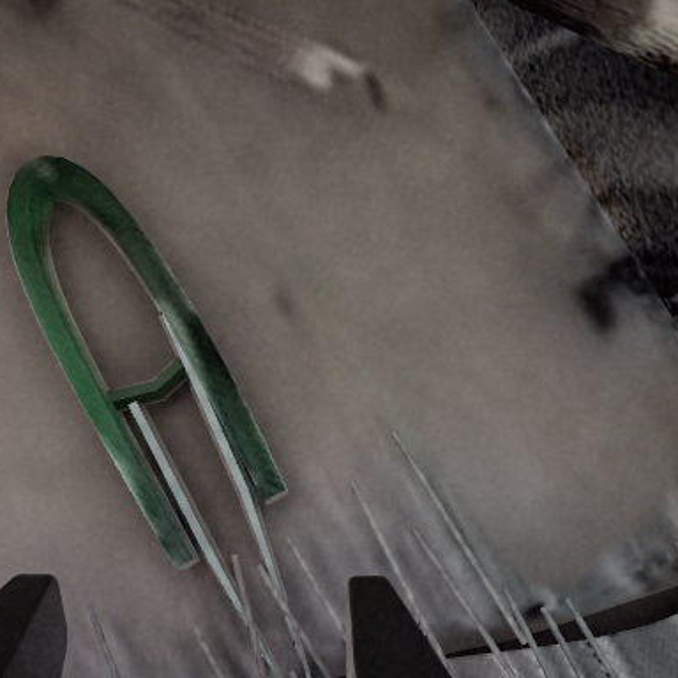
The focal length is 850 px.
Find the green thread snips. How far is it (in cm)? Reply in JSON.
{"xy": [191, 334], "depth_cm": 13.2}
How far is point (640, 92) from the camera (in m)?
0.124
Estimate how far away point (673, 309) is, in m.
0.142
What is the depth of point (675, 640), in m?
0.116
